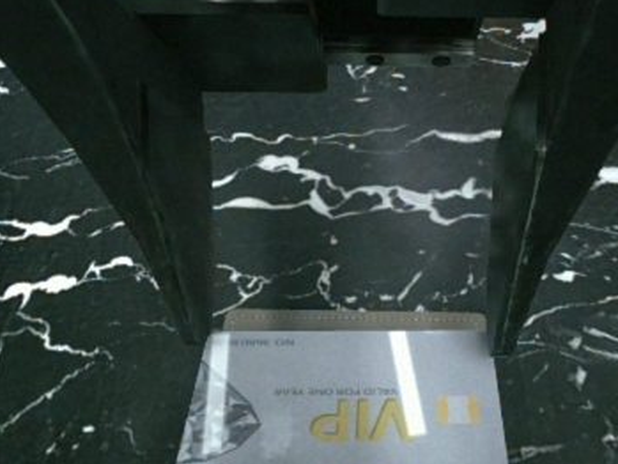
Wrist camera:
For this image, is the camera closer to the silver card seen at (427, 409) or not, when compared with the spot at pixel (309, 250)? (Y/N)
Y

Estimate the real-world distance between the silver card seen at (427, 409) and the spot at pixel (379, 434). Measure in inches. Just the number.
0.6

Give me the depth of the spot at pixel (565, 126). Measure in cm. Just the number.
11.8

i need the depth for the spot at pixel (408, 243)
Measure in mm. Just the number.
258

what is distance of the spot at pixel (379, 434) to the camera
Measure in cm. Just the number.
15.3

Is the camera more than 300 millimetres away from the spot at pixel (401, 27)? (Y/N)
N

